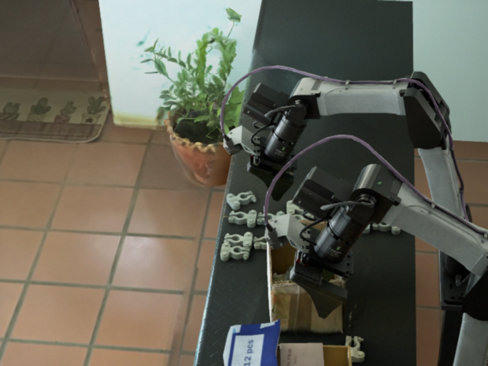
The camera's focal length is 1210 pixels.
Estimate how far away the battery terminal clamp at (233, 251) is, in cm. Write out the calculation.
Real span ≈ 6.3 cm
Edges: (220, 251), (249, 251)
Apparent span = 249 - 220 = 29 px
Depth = focal length · real span / apparent span = 1210 · 6.3 / 29 = 262.9 cm
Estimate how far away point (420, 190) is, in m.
4.415
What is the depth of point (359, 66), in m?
3.237
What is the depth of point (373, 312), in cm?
249.0
